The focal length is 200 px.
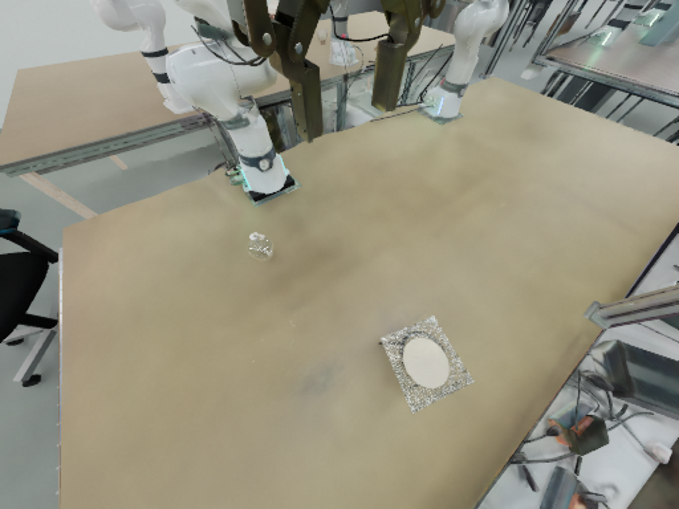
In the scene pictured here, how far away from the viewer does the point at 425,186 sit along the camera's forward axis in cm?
81.2

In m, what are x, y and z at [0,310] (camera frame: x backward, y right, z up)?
(-0.823, -1.372, -0.228)

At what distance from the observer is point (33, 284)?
35.99 inches

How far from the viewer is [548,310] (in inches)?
21.94

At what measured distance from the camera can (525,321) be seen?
1.779ft

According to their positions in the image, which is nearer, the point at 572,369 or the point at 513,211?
the point at 572,369

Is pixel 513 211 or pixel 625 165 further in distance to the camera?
pixel 625 165

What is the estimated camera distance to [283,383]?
467 mm

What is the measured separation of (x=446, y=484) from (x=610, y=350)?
501 mm

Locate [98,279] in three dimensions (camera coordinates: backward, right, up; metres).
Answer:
(-0.598, -0.708, -0.072)

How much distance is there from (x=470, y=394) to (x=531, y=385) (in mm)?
148

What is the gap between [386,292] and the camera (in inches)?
22.91

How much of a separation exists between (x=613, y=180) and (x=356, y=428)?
134.3 cm

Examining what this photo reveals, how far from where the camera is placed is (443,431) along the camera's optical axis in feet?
1.395

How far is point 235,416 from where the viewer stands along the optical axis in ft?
1.429

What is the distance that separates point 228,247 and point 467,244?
77.9 cm

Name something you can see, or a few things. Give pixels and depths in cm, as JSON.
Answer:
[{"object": "wire gauze", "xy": [427, 358], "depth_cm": 37.6}, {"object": "clear glass alcohol lamp", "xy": [261, 253], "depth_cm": 57.6}]

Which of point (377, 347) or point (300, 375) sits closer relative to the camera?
point (300, 375)
